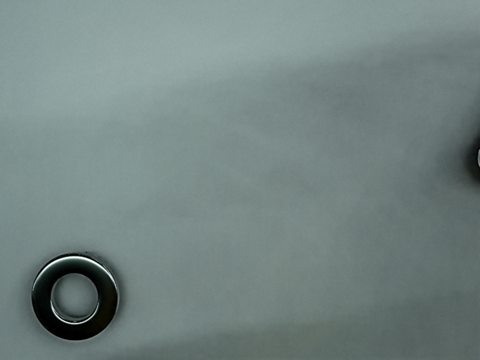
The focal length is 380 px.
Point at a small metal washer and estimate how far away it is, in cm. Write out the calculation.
Location: (102, 316)
Edge pixels: (44, 327), (106, 264)
Size in pixels = √((106 - 44)² + (327 - 264)²) = 88 px
Physical size ≈ 2.0 cm
Depth = focal length · physical size / size in pixels = 380 · 2.0 / 88 = 8.6 cm
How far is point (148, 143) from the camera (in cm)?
8.7
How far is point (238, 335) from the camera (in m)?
0.088
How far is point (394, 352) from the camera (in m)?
0.088
